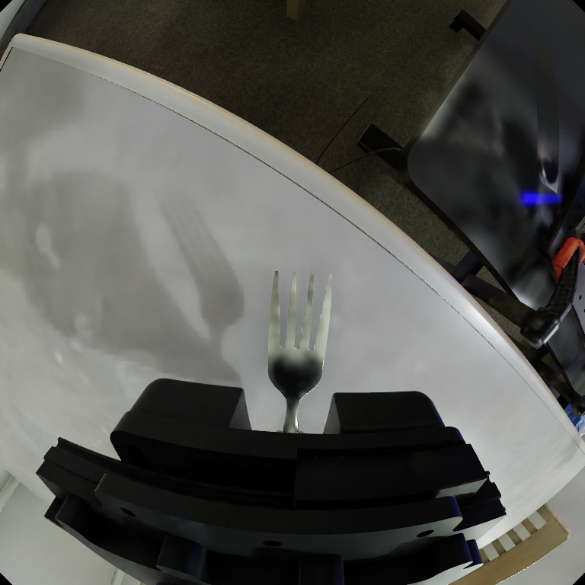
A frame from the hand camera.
I'm wondering how far the spot at pixel (248, 231) is from the spot at pixel (97, 328). Use centimeters.

12.7 cm

How far would I have to move to get from the spot at pixel (245, 151) to the spot at pixel (261, 87) in a straight line (centimeters)?

83.7 cm

What is the direct line distance between the spot at pixel (244, 145) and the spot at pixel (346, 548) (centimeters)?

15.1 cm

How far from the camera would you say the spot at pixel (245, 151) is (centimeters)?

12.8 cm

what is distance of the spot at pixel (346, 548) to the camera
Use centimeters.

2.5 cm

What depth would a depth sensor at the camera report for the spot at pixel (248, 231) (centimeters)?

14.1 cm

The spot at pixel (244, 145) vs the spot at pixel (97, 328): is the first one nearer the camera? (Y/N)

Y

